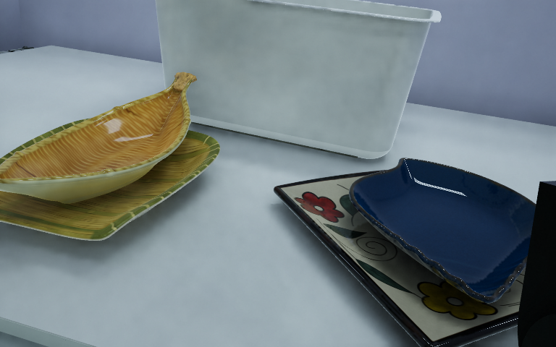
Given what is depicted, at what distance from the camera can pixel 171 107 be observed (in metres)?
0.497

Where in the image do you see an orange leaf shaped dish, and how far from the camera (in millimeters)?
[69, 153], 406 millimeters

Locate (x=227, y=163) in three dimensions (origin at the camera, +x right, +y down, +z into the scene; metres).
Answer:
(-0.056, -0.011, 0.502)

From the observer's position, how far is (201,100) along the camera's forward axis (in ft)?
1.895

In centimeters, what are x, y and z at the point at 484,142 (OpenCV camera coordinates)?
(30.6, -4.7, 66.9)

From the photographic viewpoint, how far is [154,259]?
33.0 centimetres

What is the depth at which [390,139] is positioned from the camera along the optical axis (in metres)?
0.535

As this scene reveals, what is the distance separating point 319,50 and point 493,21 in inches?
16.71

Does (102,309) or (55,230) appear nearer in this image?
(102,309)

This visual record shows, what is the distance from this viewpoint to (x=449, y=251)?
35.0cm

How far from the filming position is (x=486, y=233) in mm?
381

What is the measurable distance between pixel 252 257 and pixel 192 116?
0.983 ft

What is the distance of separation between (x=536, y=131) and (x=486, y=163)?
235 millimetres

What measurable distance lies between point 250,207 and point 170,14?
0.273 m

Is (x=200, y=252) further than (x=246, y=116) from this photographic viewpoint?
No

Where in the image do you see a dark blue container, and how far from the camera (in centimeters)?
(415, 198), 42.9 centimeters

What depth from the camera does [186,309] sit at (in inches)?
11.28

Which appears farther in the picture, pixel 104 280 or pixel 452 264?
pixel 452 264

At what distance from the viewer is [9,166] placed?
0.323 m
